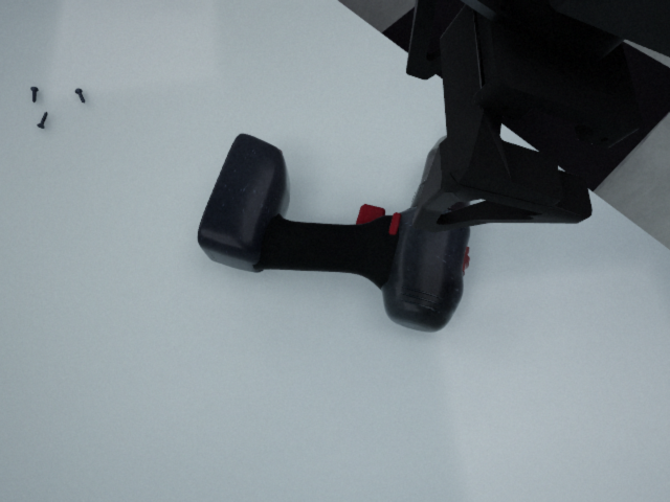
Input: Please tell me the depth of the surface at (610, 8) as seen from the camera.
Output: 14.4 cm
Input: What's the distance from my viewpoint to the dark cordless drill @ (389, 247)?
Output: 37.1 cm
Input: What distance separates the surface at (246, 263) from the camera?
Output: 38.1 cm
Input: Find the depth of the surface at (563, 123).
Output: 102.4 cm
